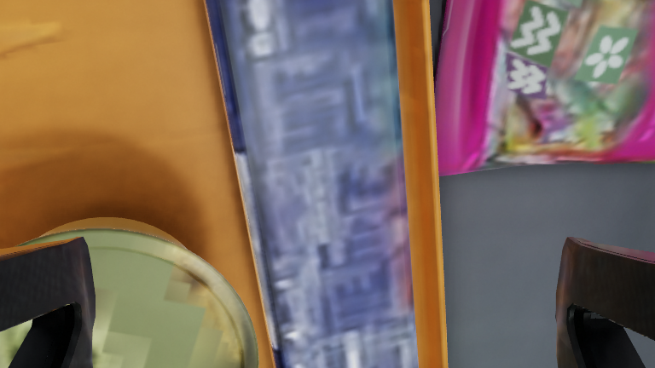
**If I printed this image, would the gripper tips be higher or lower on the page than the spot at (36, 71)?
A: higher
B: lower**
B: lower

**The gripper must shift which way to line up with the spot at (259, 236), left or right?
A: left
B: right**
A: left

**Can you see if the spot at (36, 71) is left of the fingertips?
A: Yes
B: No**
A: Yes

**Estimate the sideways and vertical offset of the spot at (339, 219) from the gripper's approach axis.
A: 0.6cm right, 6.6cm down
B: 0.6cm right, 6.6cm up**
A: 0.6cm right, 6.6cm down

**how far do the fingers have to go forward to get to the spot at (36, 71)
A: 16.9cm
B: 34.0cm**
A: 16.9cm

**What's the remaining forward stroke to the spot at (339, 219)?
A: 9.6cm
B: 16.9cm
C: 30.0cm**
B: 16.9cm

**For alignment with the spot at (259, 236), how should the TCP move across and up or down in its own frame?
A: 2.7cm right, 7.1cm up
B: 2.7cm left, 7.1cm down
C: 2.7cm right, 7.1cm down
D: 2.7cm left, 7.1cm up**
B: 2.7cm left, 7.1cm down

